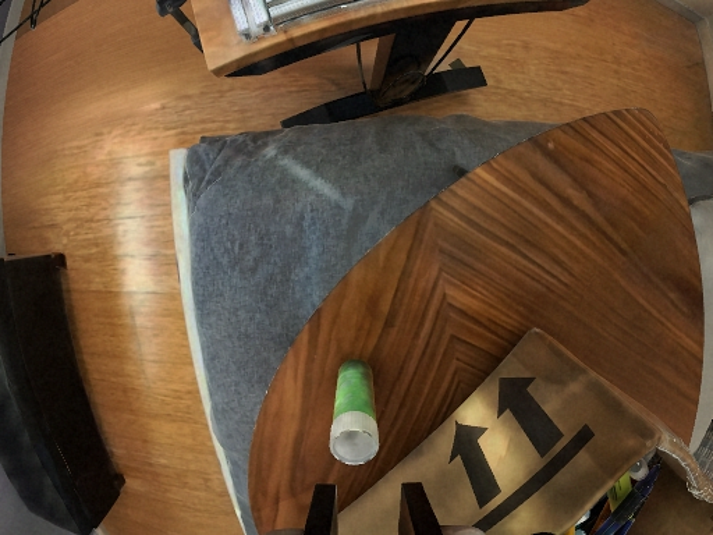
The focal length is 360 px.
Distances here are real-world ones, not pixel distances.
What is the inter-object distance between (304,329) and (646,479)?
22.7 cm

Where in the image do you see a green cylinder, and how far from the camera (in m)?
(351, 390), 0.148 m

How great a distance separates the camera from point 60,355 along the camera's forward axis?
1.05 meters

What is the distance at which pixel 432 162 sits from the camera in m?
0.65

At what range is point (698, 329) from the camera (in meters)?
0.18

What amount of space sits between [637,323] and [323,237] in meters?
0.51

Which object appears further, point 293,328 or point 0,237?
point 0,237

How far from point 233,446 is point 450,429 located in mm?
742

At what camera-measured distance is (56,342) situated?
1.03 m

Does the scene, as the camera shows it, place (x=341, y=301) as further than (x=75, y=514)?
No

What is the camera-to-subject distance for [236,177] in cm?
64.2

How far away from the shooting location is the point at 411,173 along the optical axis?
2.056 feet

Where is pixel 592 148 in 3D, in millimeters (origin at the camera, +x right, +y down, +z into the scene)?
(133, -67, 162)

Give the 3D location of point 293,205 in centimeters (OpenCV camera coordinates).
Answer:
(-11.4, -11.1, 62.5)

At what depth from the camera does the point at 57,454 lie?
0.89 m

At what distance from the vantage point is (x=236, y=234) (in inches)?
25.05

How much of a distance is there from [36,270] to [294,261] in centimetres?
112.1

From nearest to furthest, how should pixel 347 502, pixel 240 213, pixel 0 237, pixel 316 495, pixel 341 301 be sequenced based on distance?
pixel 316 495 < pixel 341 301 < pixel 347 502 < pixel 240 213 < pixel 0 237
